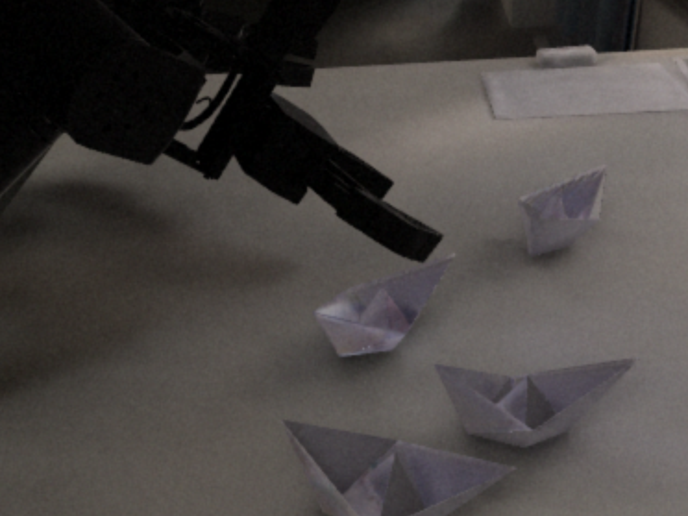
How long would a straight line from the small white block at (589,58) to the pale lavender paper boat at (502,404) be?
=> Around 98.8 cm.
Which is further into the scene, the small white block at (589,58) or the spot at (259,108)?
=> The small white block at (589,58).
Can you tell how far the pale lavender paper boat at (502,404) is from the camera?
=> Around 78.0 cm.
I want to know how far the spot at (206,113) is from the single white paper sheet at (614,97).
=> Around 94.1 cm.
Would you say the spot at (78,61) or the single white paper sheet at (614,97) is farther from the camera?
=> The single white paper sheet at (614,97).
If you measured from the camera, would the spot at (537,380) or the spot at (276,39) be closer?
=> The spot at (276,39).
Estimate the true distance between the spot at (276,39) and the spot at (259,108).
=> Around 5.2 cm.
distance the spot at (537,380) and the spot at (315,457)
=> Around 21.6 cm.
